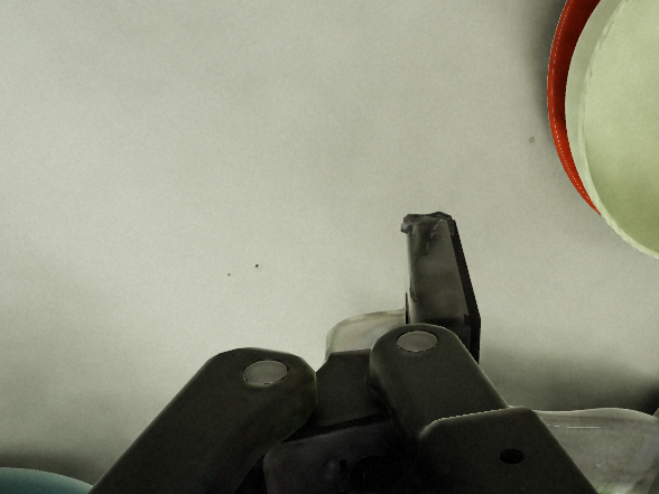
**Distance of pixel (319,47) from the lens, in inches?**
about 9.8 inches

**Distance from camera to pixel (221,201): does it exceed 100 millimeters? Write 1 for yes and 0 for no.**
1

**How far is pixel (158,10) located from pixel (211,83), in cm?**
about 2.1 centimeters

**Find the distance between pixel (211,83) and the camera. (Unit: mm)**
about 244 millimeters

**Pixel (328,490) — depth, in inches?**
about 4.8 inches

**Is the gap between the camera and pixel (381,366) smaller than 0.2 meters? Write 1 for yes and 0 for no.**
1

